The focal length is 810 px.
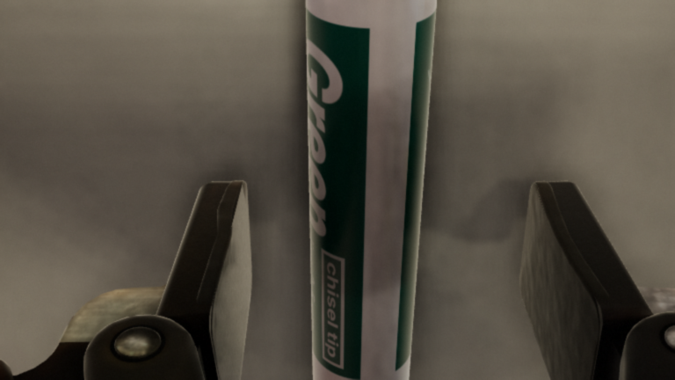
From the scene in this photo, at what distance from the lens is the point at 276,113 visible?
131 millimetres

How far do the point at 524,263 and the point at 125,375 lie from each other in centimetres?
7.2

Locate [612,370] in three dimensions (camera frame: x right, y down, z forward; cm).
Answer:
(3.3, 2.2, 9.6)

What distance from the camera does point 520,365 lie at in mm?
162

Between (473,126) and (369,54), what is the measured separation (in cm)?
3.3

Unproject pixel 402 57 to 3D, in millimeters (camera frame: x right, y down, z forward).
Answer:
(9, -17, 106)

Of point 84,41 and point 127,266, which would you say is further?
point 127,266

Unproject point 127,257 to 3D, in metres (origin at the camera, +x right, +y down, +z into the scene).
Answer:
(-0.038, 0.012, 0.147)

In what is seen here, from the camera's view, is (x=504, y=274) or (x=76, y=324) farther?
(x=504, y=274)

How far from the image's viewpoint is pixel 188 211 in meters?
0.141

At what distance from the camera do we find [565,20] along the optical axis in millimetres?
122

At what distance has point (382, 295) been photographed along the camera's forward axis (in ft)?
0.421

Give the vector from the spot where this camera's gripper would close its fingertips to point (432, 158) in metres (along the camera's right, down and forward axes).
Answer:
(0.008, -0.011, 0.002)

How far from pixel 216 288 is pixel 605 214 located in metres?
0.075

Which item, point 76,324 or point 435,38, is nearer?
point 76,324

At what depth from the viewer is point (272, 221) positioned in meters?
0.143

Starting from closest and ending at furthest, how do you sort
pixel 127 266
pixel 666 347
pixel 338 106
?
pixel 666 347 → pixel 338 106 → pixel 127 266

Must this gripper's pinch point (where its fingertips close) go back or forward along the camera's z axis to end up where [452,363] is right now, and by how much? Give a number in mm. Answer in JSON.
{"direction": "forward", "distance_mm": 28}

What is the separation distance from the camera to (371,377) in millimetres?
138

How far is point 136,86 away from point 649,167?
0.282 feet

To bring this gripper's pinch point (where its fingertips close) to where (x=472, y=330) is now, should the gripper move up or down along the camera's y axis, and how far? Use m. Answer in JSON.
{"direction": "down", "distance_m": 0.021}

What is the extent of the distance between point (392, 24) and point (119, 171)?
0.058m

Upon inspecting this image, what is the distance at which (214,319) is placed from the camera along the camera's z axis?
0.098m

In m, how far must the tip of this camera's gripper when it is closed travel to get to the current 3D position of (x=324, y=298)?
0.016

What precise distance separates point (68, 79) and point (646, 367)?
0.094 meters

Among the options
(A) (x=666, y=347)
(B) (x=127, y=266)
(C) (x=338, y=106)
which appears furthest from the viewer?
(B) (x=127, y=266)

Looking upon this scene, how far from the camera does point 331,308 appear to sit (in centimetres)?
13.2
